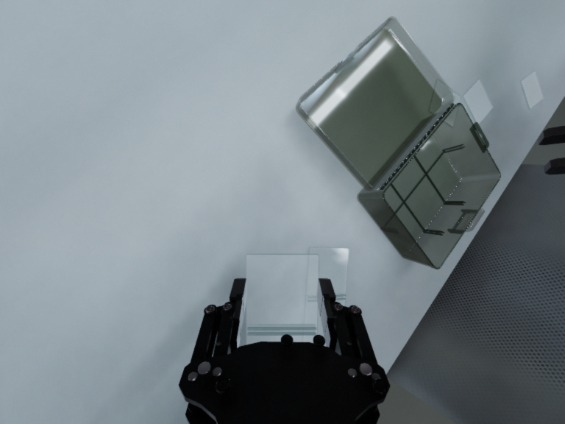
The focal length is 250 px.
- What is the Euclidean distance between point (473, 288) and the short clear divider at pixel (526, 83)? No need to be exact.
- 14 in
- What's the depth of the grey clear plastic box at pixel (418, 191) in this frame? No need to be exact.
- 13 in
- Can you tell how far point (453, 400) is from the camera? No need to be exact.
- 11 in
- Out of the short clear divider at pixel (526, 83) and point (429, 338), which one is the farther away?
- The short clear divider at pixel (526, 83)
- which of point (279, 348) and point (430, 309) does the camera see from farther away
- Point (430, 309)
